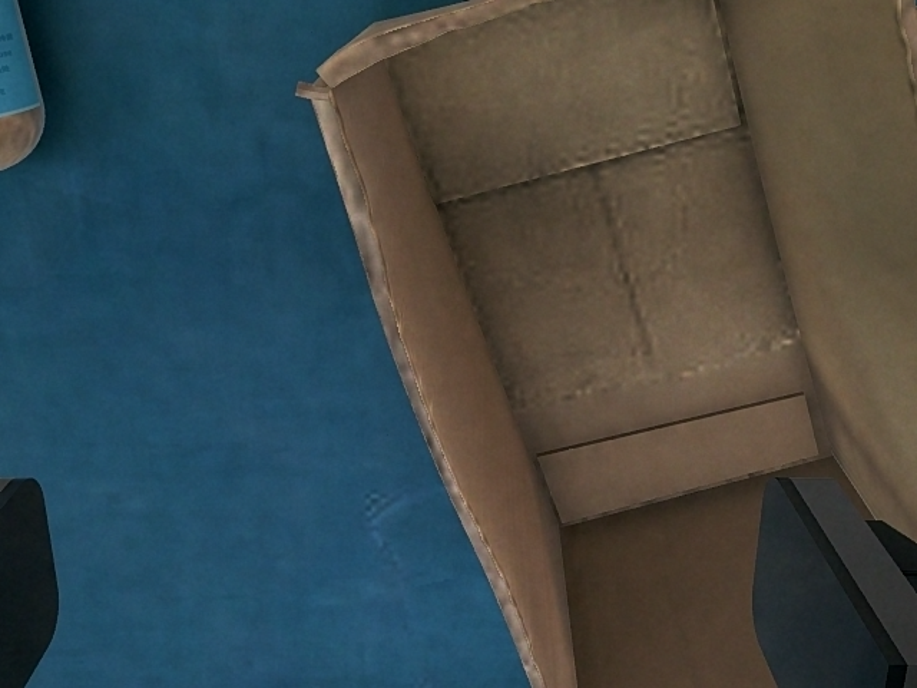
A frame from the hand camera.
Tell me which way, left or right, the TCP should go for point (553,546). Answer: right
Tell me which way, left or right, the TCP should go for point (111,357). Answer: left
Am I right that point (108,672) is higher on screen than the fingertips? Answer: no
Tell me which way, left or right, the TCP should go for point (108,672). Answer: left
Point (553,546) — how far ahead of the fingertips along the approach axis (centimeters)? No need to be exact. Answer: 25 centimeters
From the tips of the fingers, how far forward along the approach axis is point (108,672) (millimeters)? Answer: 288 millimeters
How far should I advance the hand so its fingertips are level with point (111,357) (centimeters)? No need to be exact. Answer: 29 centimeters
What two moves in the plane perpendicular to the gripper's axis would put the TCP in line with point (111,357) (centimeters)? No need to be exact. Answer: 14 centimeters to the left, 9 centimeters down
